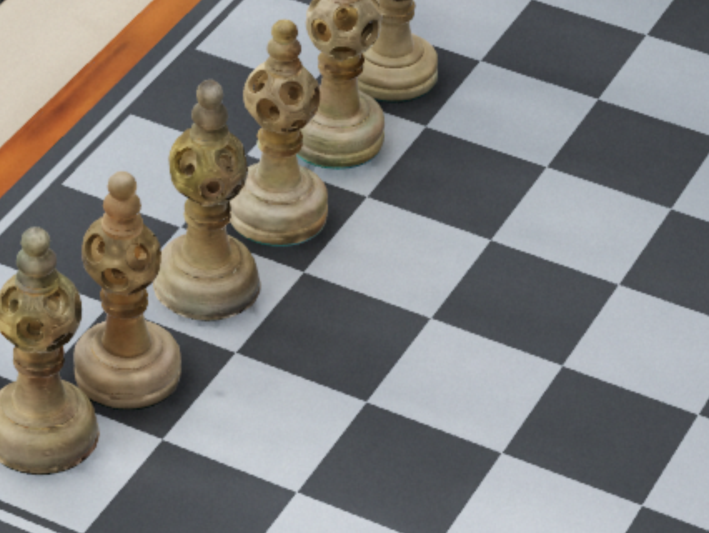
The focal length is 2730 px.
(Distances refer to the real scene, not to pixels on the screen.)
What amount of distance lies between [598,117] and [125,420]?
0.195 meters

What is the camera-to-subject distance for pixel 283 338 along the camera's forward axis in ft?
2.435

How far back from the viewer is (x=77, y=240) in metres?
0.770

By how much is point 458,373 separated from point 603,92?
141mm

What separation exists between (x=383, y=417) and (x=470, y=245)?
0.254 feet

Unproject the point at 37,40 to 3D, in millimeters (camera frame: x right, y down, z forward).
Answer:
(-103, -73, 880)

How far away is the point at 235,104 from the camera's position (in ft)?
2.704

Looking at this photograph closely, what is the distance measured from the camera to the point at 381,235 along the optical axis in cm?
77.9

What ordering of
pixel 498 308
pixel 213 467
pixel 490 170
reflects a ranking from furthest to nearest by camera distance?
pixel 490 170, pixel 498 308, pixel 213 467

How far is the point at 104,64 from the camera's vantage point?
842mm

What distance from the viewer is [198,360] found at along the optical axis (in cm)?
73.4

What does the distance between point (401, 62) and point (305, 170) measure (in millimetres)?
64

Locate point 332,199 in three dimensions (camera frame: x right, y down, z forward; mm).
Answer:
(-7, -20, 791)

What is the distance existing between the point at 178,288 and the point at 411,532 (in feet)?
0.338

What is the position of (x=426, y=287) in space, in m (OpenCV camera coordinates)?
(0.020, 0.006, 0.762)

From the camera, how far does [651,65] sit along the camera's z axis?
850 mm

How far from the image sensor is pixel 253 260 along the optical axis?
755 mm

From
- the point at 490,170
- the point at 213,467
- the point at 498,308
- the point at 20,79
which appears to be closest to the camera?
the point at 213,467

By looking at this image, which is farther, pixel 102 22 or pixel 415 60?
pixel 102 22

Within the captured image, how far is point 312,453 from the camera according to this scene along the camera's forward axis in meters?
0.708

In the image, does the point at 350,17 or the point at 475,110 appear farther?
the point at 475,110
